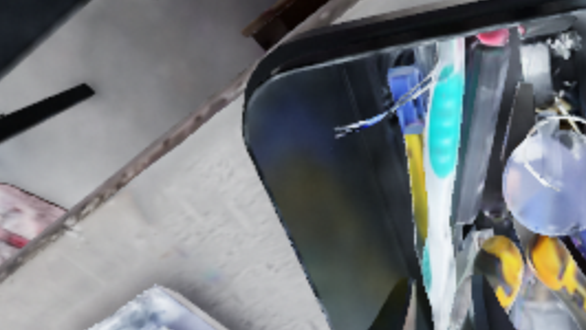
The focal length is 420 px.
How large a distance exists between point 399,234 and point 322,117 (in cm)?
7.4

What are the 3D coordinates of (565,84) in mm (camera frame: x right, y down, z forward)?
(96, -27, 122)

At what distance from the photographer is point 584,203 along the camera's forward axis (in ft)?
0.40

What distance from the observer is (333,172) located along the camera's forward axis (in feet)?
0.50

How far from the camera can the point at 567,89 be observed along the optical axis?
0.401ft

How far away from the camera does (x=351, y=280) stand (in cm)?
16.1

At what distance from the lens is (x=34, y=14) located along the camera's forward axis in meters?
0.40

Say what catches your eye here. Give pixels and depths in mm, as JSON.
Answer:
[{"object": "translucent purple disc", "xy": [540, 194], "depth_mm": 128}]

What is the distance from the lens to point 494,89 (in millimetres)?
111

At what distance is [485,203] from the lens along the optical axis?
0.15 meters

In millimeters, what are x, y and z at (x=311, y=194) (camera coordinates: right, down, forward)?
(10, 8, 142)

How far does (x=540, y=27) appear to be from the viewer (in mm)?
109
